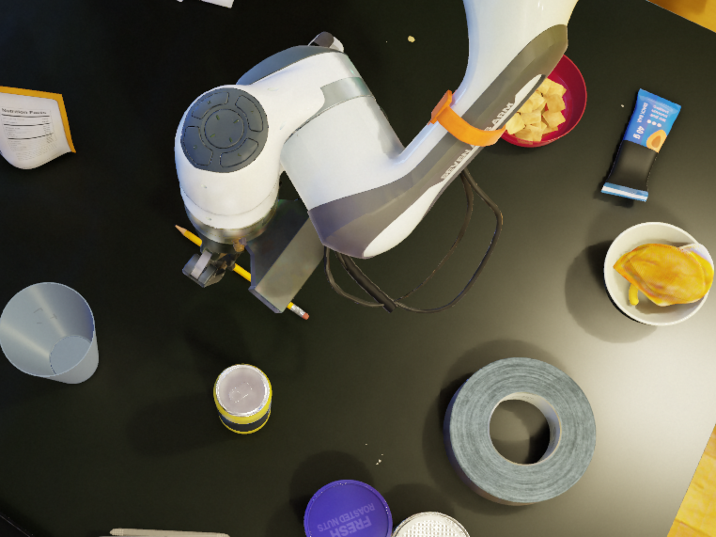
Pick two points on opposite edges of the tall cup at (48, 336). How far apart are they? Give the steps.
Actual size ≈ 9.7 cm
Edges: (48, 282), (48, 379)
Apparent size = 379 - 282 = 97 px
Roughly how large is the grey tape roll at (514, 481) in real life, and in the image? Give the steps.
Actual size ≈ 16.0 cm
Edges: (467, 485), (573, 379)
Apparent size = sqrt((573 - 467)^2 + (485 - 379)^2) = 150 px
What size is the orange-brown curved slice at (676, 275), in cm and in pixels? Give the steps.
Actual size ≈ 9.6 cm
Edges: (621, 275), (712, 275)
Apparent size = 712 - 621 = 91 px
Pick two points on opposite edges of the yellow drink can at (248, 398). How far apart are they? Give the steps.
Actual size ≈ 5.6 cm
Edges: (214, 398), (271, 398)
Apparent size = 271 - 214 = 57 px
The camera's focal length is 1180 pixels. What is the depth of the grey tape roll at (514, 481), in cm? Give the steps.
Distance = focal length * actual size / apparent size = 1180 * 16.0 / 150 = 125.9 cm
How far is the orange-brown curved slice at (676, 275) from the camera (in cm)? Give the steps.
Distance = focal length * actual size / apparent size = 1180 * 9.6 / 91 = 124.5 cm
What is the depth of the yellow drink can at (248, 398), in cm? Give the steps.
Distance = focal length * actual size / apparent size = 1180 * 5.6 / 57 = 115.9 cm
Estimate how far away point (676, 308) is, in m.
1.30
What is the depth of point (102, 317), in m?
1.33
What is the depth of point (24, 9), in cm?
140.9
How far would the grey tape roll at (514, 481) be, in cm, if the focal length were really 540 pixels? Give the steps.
Distance = focal length * actual size / apparent size = 540 * 16.0 / 150 = 57.6 cm
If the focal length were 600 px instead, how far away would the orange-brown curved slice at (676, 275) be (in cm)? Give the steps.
Distance = focal length * actual size / apparent size = 600 * 9.6 / 91 = 63.3 cm
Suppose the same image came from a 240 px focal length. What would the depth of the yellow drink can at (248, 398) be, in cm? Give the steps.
Distance = focal length * actual size / apparent size = 240 * 5.6 / 57 = 23.6 cm
